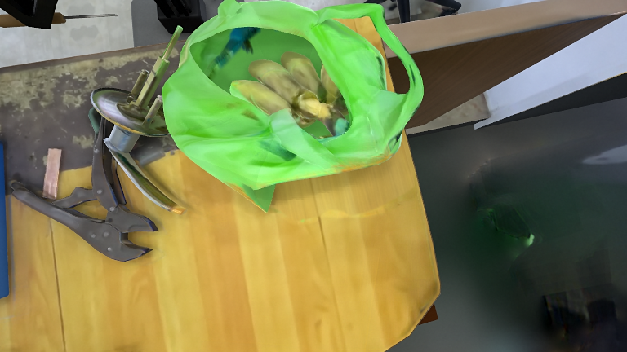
> Tell me how far into the scene the point at [399, 130] sits, measured from the camera. Measure in cm.
23.3 cm
> What distance separates the green plastic bag at pixel [375, 116] from the camera, in cm?
23.4 cm
> Along the viewing direction, how far away is the point at [350, 77], in cm?
23.7 cm
> How far do you reckon the point at [522, 9] is from the locking pliers at pixel [115, 246], in cm?
69.3 cm
> Measure the straight-line distance from the chrome door handle at pixel [111, 103] to the green plastic bag at pixel [375, 116]. Measure in cm.
26.5 cm
